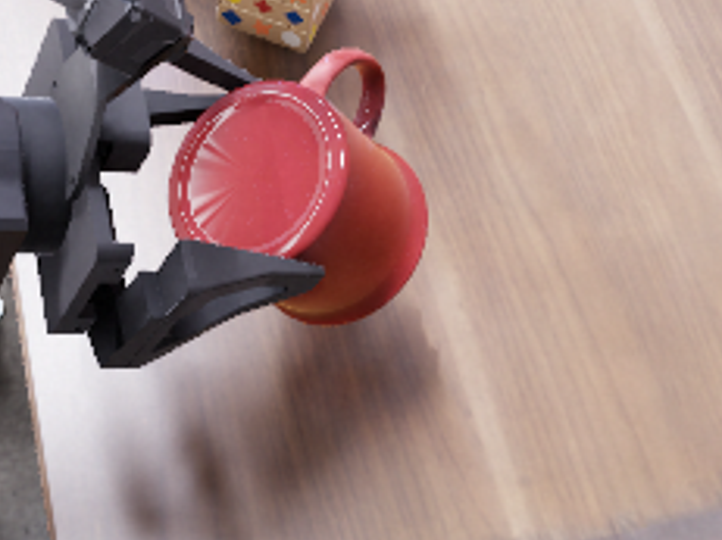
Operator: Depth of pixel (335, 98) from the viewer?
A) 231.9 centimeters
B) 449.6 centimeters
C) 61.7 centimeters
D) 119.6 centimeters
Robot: C) 61.7 centimeters
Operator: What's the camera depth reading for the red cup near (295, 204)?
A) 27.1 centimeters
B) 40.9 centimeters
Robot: B) 40.9 centimeters
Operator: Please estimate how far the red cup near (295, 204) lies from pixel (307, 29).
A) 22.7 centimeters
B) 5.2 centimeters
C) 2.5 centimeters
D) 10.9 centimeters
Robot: A) 22.7 centimeters
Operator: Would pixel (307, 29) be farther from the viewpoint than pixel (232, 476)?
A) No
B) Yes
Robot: B) Yes
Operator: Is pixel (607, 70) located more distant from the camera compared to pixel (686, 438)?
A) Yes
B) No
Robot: A) Yes
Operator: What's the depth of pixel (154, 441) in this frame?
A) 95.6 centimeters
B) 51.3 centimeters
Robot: B) 51.3 centimeters
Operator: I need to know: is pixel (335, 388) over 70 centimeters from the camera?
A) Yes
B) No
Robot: B) No
